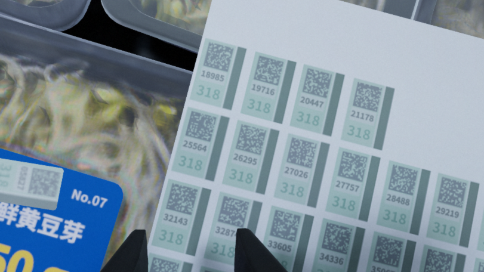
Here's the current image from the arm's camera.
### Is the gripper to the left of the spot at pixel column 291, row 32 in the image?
Yes.

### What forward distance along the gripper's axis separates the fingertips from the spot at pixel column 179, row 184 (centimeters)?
~5.0 centimeters.

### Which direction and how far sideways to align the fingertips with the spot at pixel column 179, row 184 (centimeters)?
0.3 centimeters left.

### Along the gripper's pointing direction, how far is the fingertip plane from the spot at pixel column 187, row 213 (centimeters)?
~4.4 centimeters.

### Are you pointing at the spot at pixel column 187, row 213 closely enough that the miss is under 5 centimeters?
Yes.

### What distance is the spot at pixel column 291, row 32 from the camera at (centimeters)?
~17.8 centimeters.

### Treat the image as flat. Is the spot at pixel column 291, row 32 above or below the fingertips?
Above.

